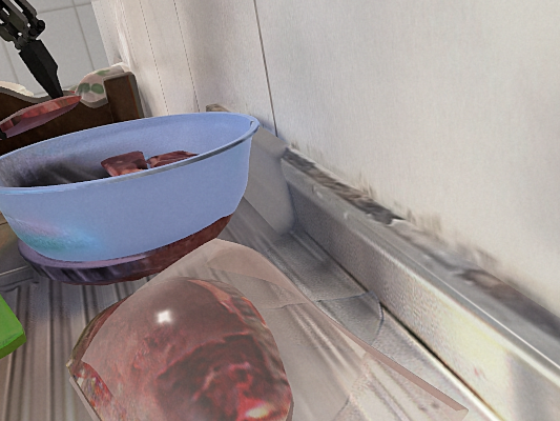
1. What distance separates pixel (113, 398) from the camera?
10.8 inches
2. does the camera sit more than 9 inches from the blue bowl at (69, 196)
yes
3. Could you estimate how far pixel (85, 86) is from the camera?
53.0 inches
